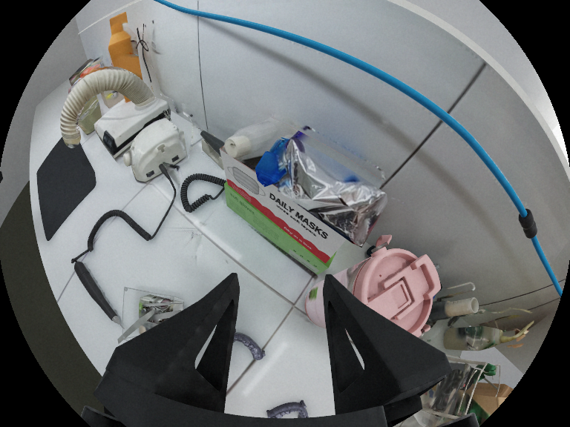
What's the distance from my viewpoint to point [228, 351] in centimeters?
about 8 centimetres

i need the depth for the green glove box located at [246, 213]
(in centimeters)
about 35 centimetres

Which is at a greater distance from the camera, the white dust collector located at [116, 130] or the bottle located at [471, 336]?
the white dust collector

dist the bottle located at [471, 336] to point [174, 153] in centimeters?
about 78 centimetres

Please verify whether the lens is less than 20 centimetres from the gray dental mold located at [259, 356]. (Y/N)
N

If I'm looking through this camera, how far away is the silver foil bag located at [317, 179] in centimeters?
about 19 centimetres

What's the camera depth reading for the black work mat located at [65, 170] in centimeters?
about 36 centimetres

